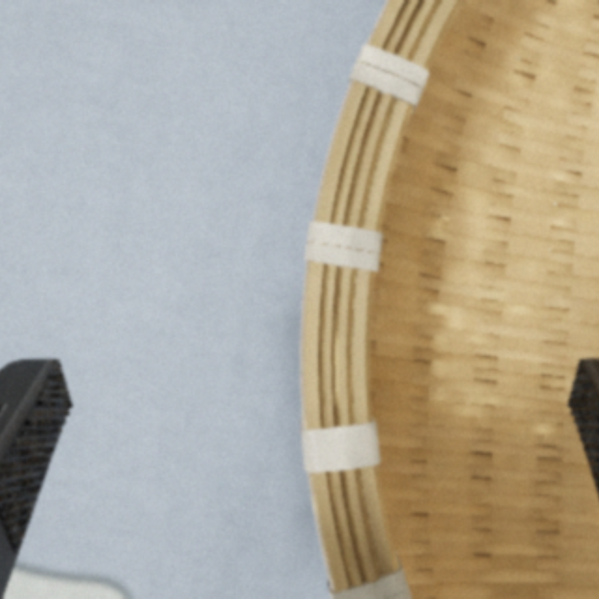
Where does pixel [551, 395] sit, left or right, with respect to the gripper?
right
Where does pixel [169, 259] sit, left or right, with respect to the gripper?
left
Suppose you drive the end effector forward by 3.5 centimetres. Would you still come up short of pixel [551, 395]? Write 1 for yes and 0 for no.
1
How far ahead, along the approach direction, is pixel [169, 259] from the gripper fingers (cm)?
around 9.3 centimetres
